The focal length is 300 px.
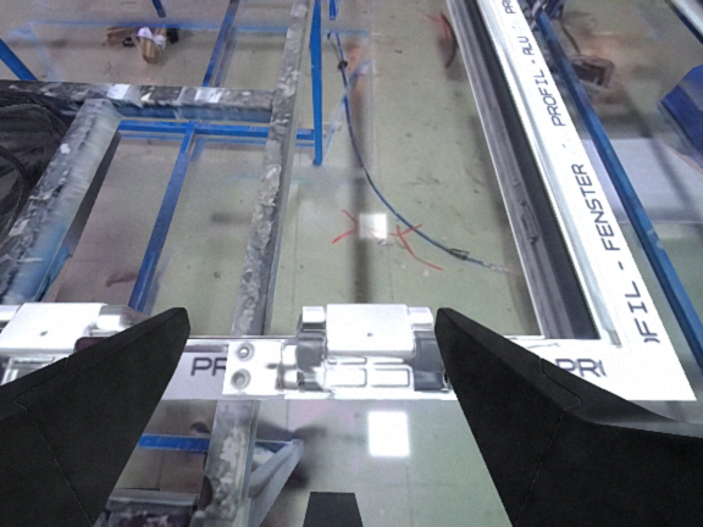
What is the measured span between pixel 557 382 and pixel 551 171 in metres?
0.415

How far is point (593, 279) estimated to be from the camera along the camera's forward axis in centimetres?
33.7

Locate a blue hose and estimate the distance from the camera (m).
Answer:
(459, 255), 1.315 m

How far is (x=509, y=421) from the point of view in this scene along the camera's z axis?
0.071m

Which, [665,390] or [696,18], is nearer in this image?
[665,390]

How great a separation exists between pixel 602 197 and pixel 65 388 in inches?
19.09

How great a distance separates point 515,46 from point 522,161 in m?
0.197

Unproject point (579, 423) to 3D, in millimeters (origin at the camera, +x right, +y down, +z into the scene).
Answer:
(38, 27, 54)

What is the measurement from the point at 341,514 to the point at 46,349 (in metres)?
0.822

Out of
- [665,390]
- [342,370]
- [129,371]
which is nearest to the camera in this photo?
[129,371]

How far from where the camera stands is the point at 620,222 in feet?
4.787

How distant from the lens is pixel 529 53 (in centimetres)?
48.7

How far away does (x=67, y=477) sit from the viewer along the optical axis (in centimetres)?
5.8

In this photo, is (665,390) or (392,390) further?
(665,390)

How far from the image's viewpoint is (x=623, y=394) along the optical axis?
0.287 meters

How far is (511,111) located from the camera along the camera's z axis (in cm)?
48.3

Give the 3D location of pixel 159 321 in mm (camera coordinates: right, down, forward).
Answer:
(-58, 17, 87)

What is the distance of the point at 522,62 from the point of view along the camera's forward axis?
1.563ft
